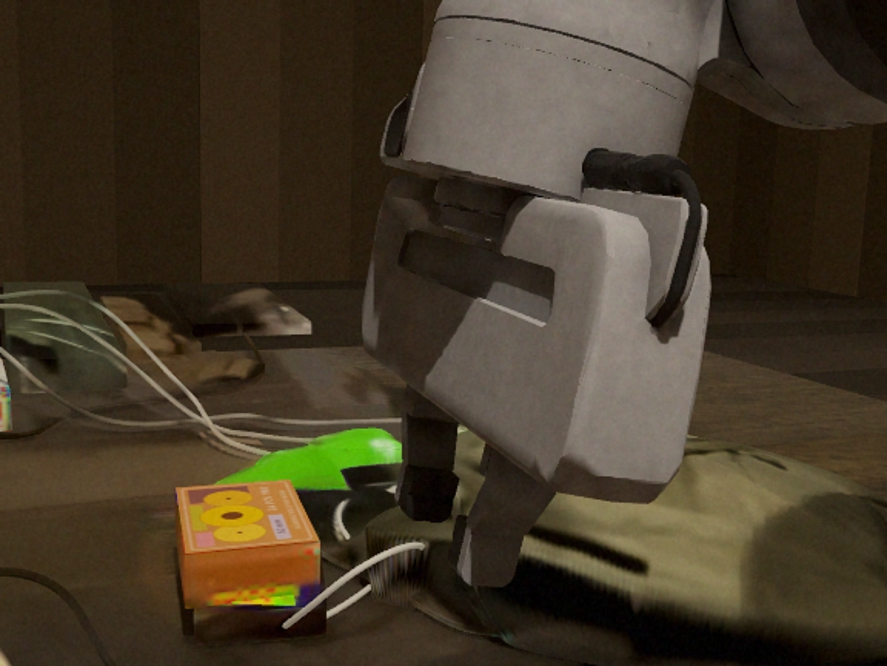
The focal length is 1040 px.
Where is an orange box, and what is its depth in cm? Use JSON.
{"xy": [268, 544], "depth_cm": 76.8}
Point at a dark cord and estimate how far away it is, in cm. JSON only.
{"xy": [17, 572], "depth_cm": 64.0}
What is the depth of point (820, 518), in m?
0.804
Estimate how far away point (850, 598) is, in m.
0.747
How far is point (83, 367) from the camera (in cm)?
148.4
